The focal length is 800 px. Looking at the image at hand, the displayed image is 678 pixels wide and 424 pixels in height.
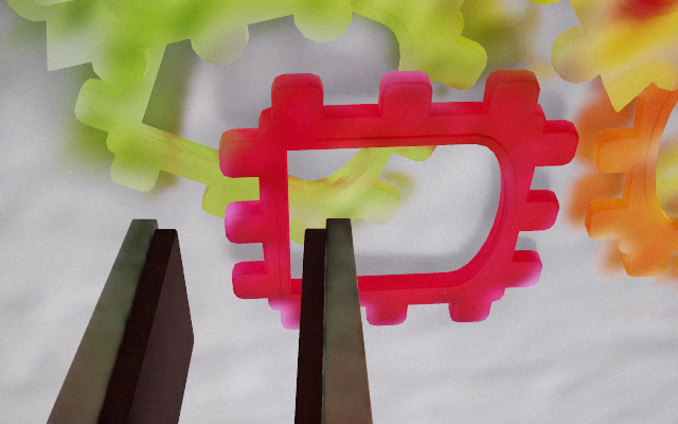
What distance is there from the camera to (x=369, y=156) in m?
0.126

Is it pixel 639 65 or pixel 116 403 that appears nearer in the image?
pixel 116 403

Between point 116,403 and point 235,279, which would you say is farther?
point 235,279

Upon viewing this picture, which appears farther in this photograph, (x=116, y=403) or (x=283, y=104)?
(x=283, y=104)

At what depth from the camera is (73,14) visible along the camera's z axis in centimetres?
10.8

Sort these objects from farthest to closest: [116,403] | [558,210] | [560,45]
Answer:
[558,210]
[560,45]
[116,403]

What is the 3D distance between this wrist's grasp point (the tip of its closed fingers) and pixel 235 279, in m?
0.017

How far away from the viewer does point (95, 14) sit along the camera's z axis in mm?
108

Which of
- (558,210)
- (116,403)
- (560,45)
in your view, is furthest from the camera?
(558,210)

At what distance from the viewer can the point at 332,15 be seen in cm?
10.7

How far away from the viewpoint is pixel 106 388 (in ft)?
0.294

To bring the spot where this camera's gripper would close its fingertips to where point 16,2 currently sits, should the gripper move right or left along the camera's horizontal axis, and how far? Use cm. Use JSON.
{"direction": "left", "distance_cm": 3.0}

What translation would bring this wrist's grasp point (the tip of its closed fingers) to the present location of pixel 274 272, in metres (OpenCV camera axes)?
(0.003, -0.001, 0.016)

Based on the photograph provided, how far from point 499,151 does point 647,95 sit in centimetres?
2.4

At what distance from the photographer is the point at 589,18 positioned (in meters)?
0.109

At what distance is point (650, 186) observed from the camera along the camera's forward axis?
0.130 m

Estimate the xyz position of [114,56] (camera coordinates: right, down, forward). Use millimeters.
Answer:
(-31, -22, 111)

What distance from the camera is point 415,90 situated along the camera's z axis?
11.3cm

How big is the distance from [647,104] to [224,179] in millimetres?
67

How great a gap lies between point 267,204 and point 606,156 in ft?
0.178

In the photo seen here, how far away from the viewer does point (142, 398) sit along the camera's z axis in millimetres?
94

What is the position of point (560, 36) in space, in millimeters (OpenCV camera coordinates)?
(31, -25, 113)

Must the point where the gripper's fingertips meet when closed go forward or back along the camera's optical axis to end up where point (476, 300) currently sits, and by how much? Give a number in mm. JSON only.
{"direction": "forward", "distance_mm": 25}

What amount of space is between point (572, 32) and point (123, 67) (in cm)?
6.3

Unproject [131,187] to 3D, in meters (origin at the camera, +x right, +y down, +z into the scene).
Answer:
(-0.034, -0.004, 0.131)

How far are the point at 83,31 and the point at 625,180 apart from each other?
3.46 inches
